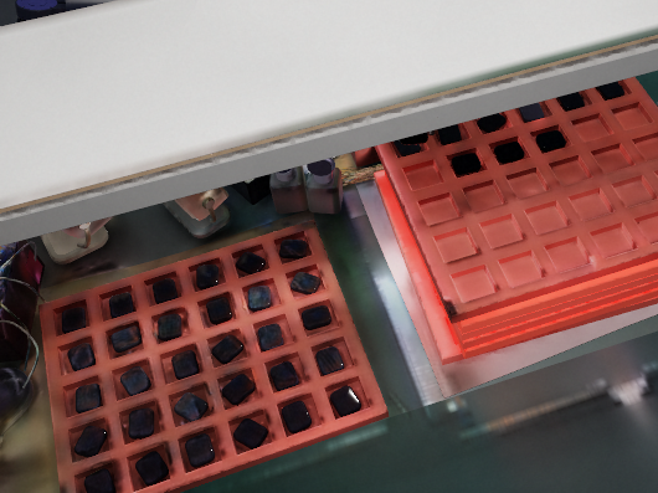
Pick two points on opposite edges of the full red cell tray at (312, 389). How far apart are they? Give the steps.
True span ≈ 44.0 cm
Edge pixels: (51, 416), (353, 322)
Span in pixels = √((353 − 51)² + (416 − 322)²) = 316 px
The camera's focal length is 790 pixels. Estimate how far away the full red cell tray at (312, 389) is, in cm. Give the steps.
Distance from the camera = focal length × true span ÷ span in pixels = 790 × 44.0 ÷ 316 = 110.0 cm
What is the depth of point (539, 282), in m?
1.07
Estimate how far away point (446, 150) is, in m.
1.22
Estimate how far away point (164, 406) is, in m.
1.10
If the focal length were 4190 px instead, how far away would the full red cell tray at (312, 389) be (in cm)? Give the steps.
Distance from the camera = focal length × true span ÷ span in pixels = 4190 × 44.0 ÷ 316 = 583.4 cm
